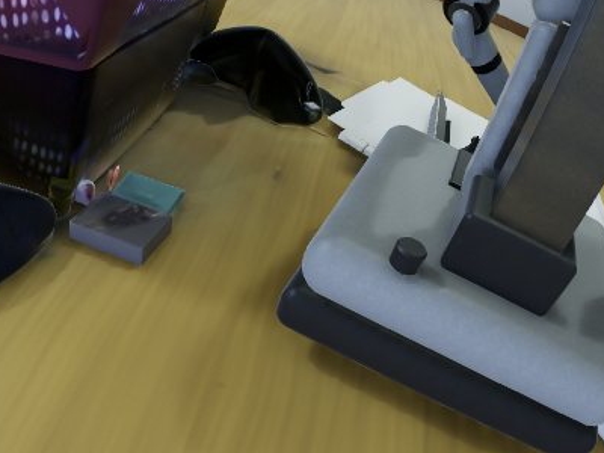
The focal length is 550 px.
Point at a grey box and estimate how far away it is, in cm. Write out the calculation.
Position in the image: (127, 224)
Edge pixels: (80, 211), (161, 243)
Size in the image = √((161 − 80)² + (243 − 211)²) = 87 px
Physical size ≈ 13.9 cm
Distance = focal length × physical size ÷ size in the image = 550 × 13.9 ÷ 87 = 87.9 cm
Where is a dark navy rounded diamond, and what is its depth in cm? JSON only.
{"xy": [3, 231], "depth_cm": 71.9}
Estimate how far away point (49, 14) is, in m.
0.642
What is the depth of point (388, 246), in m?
0.658
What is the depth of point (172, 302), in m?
0.781
